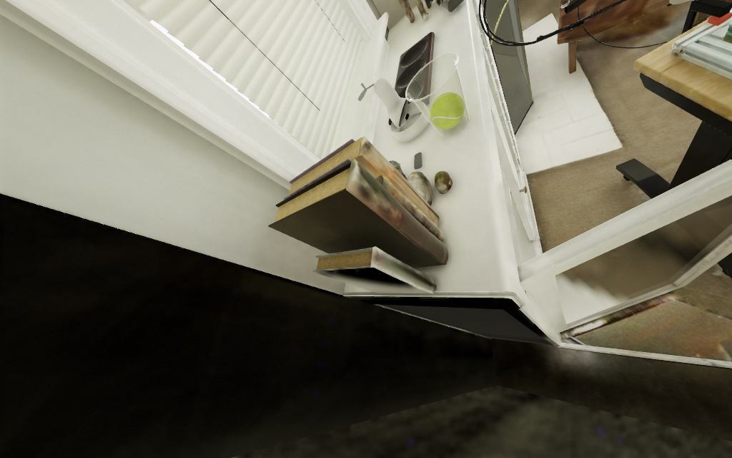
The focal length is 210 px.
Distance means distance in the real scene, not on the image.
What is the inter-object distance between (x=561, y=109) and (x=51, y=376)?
7.558 feet

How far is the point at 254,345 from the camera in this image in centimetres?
29.4

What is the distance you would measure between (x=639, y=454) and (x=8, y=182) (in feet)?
3.54

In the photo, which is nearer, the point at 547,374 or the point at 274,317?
the point at 274,317

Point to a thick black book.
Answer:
[370,222]

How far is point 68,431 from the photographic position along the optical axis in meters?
0.18

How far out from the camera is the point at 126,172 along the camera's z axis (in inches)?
9.10

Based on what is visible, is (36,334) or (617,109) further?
(617,109)

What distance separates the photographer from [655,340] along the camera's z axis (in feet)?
2.86

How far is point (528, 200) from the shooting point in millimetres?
1375

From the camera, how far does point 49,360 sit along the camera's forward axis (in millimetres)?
177

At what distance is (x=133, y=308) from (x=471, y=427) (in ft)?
2.10

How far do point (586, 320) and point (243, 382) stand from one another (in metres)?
1.31

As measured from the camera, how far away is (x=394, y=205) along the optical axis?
0.23 meters

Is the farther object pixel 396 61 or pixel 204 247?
pixel 396 61

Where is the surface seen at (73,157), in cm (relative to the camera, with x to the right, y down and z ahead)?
(-28.3, -7.0, 20.6)

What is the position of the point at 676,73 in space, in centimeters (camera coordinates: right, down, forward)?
(91.2, -45.6, 62.5)

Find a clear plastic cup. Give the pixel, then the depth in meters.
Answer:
(438, 94), 0.341 meters

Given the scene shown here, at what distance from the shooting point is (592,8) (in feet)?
4.39
